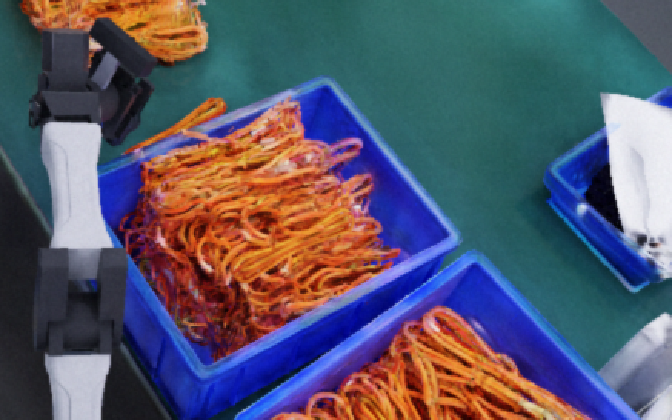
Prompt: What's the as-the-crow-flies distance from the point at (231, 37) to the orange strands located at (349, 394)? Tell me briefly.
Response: Close to 0.68 m.

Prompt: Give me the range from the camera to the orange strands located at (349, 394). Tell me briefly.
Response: It's 1.46 m away.

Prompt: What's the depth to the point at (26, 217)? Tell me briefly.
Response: 2.40 m from the camera.

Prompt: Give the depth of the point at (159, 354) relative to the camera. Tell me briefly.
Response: The point at (159, 354) sits about 1.44 m away.

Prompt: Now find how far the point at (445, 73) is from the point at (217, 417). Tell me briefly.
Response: Somewhere around 0.76 m.

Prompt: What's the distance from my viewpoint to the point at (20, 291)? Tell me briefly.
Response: Roughly 2.30 m from the viewpoint.

